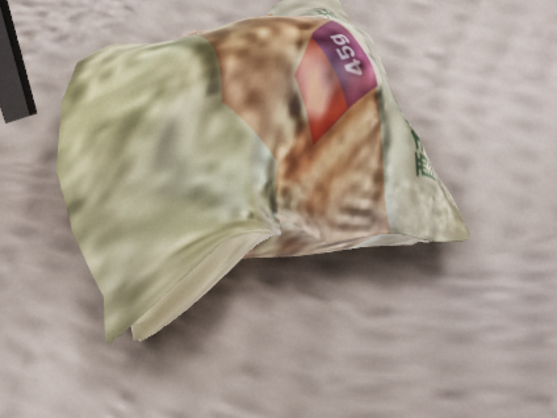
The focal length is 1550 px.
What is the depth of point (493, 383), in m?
0.327
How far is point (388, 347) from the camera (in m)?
0.333
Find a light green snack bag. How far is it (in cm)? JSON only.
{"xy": [199, 199], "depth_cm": 32.6}
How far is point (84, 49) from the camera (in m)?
0.395
